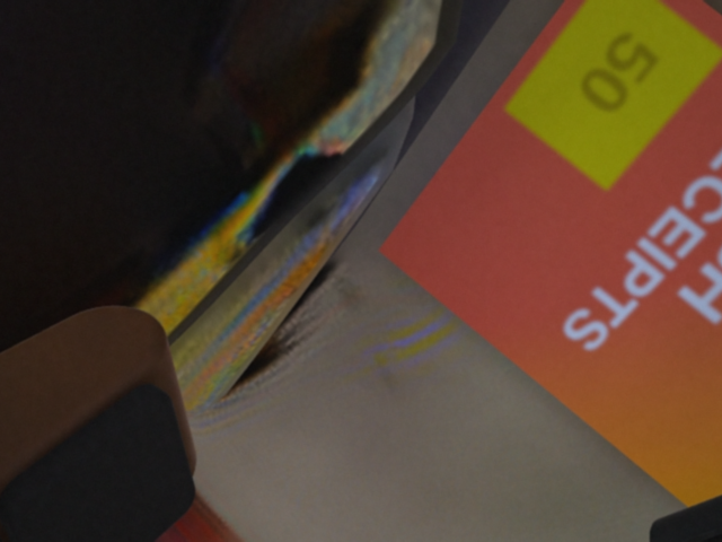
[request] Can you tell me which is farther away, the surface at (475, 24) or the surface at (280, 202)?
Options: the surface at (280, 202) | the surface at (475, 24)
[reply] the surface at (475, 24)
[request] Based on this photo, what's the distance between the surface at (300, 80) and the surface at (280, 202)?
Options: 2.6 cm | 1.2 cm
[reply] 2.6 cm
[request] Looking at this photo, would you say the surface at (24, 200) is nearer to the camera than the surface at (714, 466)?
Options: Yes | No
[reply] Yes
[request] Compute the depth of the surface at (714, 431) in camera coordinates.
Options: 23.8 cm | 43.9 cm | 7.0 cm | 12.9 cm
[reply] 23.8 cm
